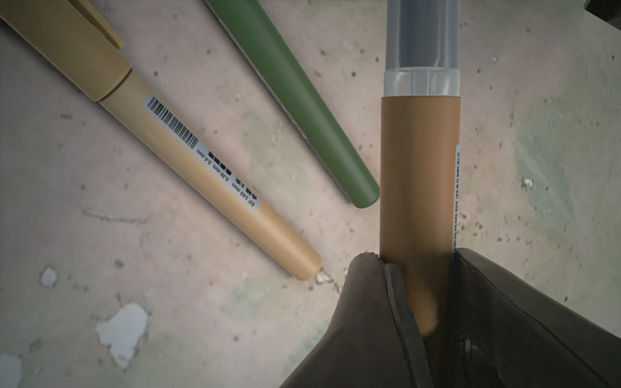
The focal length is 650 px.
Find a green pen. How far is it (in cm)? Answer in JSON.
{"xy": [355, 181], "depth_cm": 19.8}
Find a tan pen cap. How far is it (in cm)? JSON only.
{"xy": [87, 66], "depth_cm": 15.0}
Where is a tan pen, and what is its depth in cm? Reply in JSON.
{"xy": [135, 106], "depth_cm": 15.8}
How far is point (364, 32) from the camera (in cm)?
20.6
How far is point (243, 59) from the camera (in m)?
0.184
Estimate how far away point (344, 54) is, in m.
0.203
